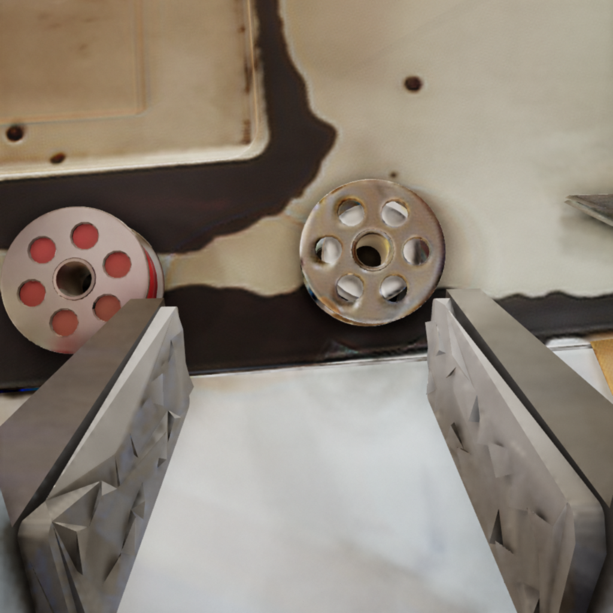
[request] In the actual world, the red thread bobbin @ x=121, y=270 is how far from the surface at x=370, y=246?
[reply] ~0.048 metres
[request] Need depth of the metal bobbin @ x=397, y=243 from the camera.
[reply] ~0.096 metres
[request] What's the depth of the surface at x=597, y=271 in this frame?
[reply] ~0.107 metres
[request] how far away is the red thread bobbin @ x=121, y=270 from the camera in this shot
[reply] ~0.096 metres
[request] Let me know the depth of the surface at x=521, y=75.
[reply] ~0.111 metres
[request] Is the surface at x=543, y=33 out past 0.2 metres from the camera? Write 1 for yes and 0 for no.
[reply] 0
